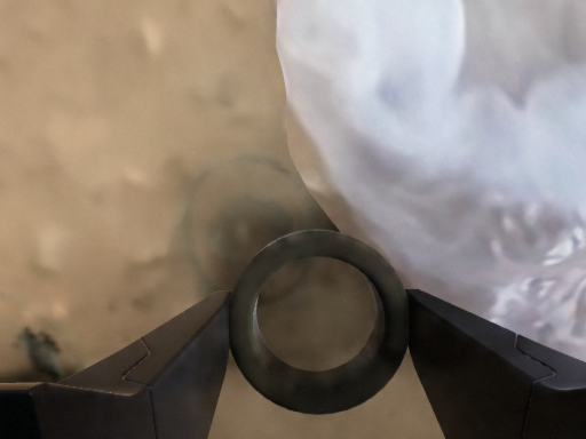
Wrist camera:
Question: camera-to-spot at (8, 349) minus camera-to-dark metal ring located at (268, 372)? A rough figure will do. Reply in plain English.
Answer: About 6 centimeters.

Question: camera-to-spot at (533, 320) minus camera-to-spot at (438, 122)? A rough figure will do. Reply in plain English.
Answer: About 3 centimeters.

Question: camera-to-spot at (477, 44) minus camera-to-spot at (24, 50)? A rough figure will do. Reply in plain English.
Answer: About -5 centimeters.

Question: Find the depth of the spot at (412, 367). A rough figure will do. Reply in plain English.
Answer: Looks like 16 centimeters.

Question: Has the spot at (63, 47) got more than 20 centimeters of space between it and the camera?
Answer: no

